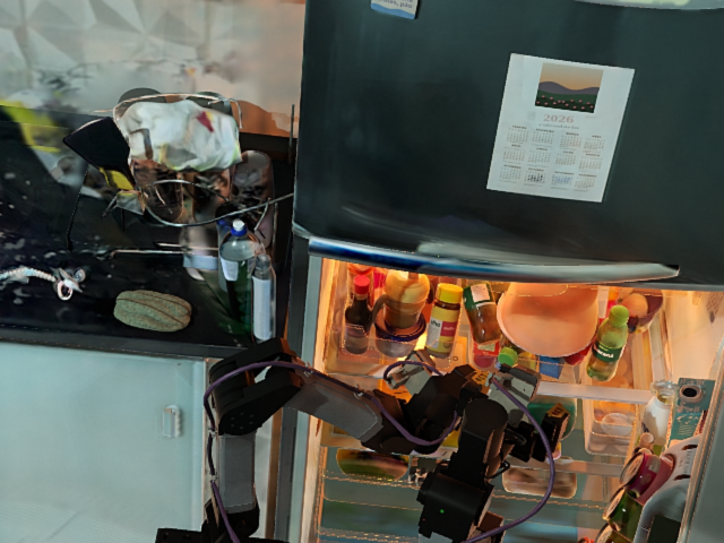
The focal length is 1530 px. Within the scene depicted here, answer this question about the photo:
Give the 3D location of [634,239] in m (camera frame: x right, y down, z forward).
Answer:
(0.365, -0.043, 2.049)

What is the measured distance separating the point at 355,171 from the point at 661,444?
2.194ft

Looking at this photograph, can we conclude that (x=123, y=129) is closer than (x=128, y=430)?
Yes

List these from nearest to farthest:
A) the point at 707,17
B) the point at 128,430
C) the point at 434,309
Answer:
1. the point at 707,17
2. the point at 434,309
3. the point at 128,430

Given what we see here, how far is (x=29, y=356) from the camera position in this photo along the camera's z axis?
2.633 metres

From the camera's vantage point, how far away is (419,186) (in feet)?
6.635

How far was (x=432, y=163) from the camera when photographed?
1.991m

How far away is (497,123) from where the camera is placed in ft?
6.328

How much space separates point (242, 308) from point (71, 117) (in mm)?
586

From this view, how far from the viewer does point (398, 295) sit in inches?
98.57

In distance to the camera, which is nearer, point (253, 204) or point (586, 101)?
point (586, 101)

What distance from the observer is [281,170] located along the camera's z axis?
9.281ft

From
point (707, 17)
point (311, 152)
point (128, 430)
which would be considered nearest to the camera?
point (707, 17)

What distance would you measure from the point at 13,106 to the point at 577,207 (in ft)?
4.233

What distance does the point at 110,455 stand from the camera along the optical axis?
280.7cm

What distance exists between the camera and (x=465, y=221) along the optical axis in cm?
204.9

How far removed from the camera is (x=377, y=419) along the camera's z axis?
7.196 feet

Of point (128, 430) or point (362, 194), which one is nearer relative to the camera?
point (362, 194)

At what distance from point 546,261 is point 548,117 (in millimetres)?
251

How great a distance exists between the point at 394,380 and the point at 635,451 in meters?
0.381

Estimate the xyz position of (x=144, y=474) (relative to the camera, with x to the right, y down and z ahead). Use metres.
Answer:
(-0.405, 0.378, 2.840)

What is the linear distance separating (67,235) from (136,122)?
24.7 cm

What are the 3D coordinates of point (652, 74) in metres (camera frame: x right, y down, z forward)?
(0.353, -0.240, 1.856)
